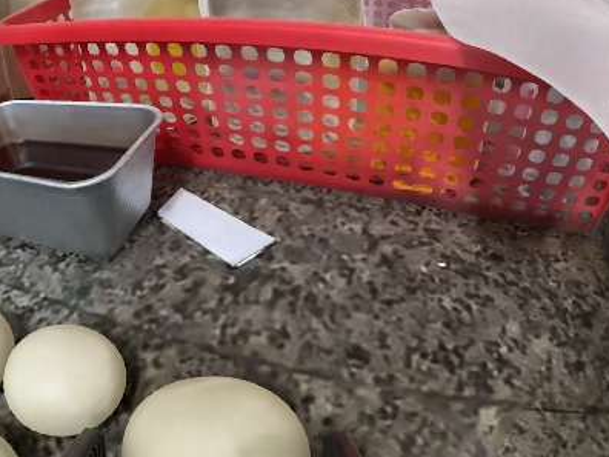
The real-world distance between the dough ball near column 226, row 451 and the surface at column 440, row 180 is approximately 20.1cm.
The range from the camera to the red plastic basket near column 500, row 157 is 24.9cm.
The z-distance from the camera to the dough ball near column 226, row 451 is 13.1cm.
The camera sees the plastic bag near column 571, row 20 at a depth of 14.2cm.
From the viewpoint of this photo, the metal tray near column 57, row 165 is 29.1cm away.
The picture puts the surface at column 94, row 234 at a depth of 22.9cm.
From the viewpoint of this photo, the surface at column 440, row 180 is 27.4cm away.
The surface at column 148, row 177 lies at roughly 26.4cm from the camera.
